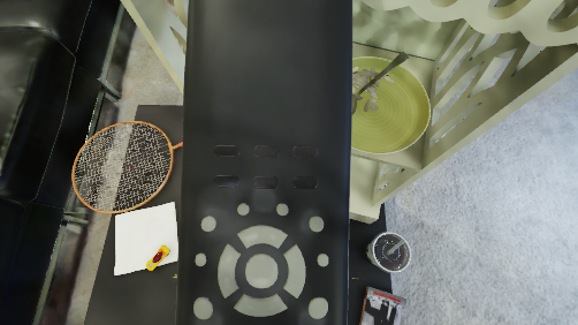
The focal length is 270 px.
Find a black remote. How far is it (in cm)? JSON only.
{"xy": [244, 279], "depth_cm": 8.4}
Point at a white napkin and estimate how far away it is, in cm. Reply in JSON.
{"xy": [153, 226], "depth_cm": 77.8}
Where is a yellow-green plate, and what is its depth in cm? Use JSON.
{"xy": [397, 113], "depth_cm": 46.9}
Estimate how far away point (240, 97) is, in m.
0.09
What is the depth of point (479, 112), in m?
0.31
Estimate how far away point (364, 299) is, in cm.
73.6
